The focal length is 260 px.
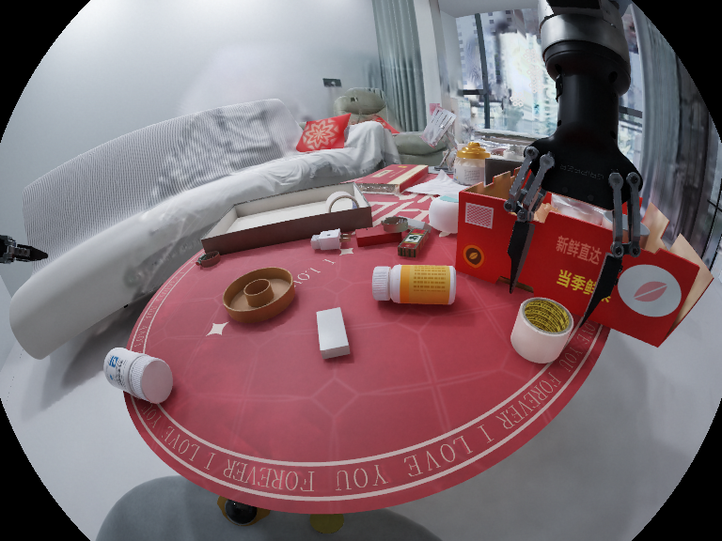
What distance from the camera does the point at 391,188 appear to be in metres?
0.60

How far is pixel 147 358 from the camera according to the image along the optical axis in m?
0.16

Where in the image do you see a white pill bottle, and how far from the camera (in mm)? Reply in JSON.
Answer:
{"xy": [143, 371], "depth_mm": 144}

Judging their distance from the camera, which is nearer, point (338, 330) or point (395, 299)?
point (338, 330)

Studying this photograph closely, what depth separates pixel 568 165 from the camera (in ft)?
0.43

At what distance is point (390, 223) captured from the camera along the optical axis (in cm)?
38.4

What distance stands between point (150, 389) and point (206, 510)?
0.661 ft

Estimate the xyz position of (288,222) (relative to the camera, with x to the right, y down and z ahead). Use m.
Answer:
(-0.114, -0.075, 0.396)

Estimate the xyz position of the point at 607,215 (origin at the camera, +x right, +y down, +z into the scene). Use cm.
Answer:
(31.6, -7.0, 22.8)

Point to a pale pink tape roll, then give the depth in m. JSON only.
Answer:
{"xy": [553, 345], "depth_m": 0.153}

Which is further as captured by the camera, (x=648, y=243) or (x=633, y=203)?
(x=648, y=243)

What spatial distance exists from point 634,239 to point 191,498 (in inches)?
19.91

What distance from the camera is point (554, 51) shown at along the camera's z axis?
0.10 m

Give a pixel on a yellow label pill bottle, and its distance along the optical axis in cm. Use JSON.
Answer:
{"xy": [415, 279], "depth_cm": 22.9}

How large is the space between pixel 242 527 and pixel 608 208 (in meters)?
0.45

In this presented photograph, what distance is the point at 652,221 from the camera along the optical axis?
0.744 ft

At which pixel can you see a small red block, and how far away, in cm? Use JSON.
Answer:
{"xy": [375, 239], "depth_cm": 36.5}

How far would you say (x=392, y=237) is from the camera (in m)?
0.37

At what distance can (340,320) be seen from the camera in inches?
8.81

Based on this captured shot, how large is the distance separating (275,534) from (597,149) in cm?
44.7

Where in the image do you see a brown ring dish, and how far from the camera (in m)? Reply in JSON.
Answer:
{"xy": [258, 301], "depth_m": 0.265}

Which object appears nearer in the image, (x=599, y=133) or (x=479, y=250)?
(x=599, y=133)
